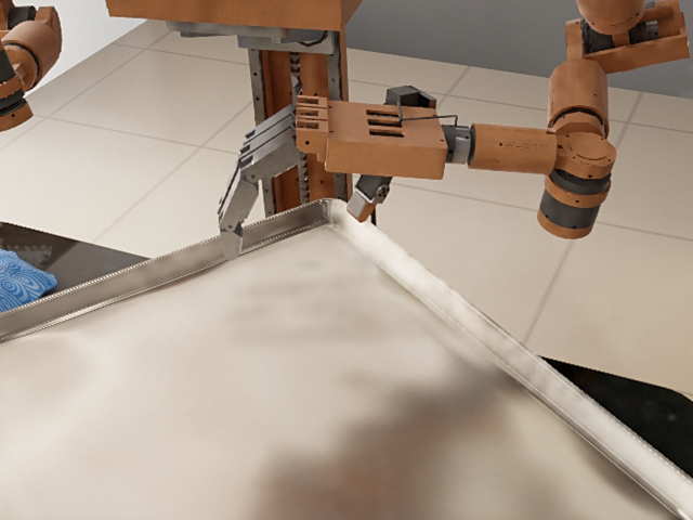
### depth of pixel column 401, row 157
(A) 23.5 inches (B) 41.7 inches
B

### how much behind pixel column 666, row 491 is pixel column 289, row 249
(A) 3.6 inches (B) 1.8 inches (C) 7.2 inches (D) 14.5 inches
D

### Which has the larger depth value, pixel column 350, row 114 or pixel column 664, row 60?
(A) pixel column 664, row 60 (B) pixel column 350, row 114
A

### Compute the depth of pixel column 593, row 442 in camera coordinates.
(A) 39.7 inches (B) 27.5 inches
A

